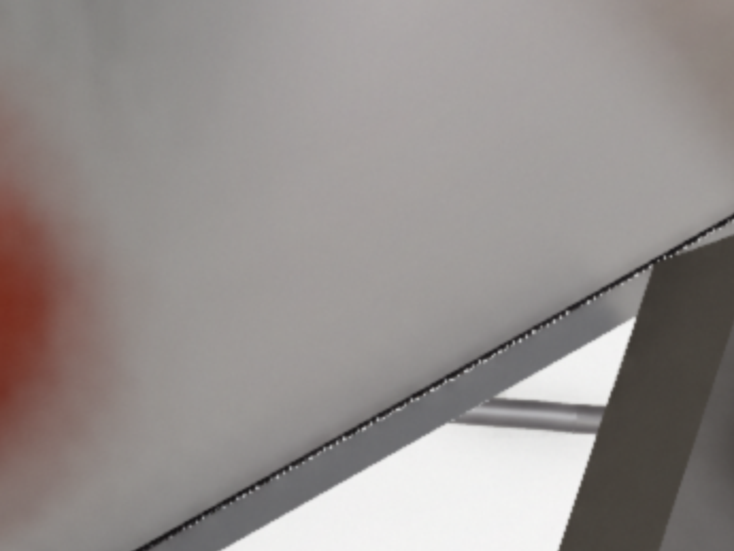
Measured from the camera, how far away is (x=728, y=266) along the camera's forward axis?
1075 mm

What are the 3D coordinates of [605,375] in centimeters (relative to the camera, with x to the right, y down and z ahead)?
(4.7, 2.0, 139.0)

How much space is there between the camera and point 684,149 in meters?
1.263

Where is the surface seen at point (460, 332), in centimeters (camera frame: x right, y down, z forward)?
(1.7, 1.0, 126.3)

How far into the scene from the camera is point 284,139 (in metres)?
1.173

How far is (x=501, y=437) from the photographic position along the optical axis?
54.38 inches

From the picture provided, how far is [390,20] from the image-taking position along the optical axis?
3.823 feet

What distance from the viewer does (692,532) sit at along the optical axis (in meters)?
1.046

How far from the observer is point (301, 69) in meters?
1.159

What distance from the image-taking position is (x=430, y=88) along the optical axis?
3.905 ft

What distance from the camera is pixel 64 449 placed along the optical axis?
1.207 meters

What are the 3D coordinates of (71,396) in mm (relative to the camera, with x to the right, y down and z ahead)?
(-50, 21, 1194)
